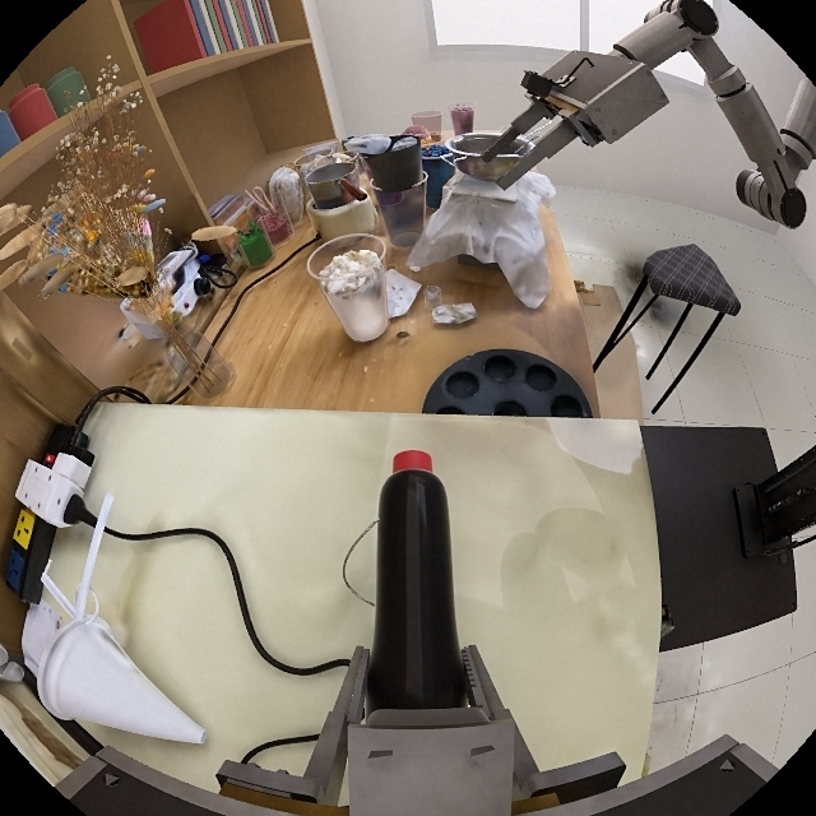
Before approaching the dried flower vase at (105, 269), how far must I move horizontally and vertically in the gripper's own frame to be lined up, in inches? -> Shift 13.0 inches left and 11.1 inches up.
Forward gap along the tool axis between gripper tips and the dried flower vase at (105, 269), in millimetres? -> Approximately 93 millimetres.
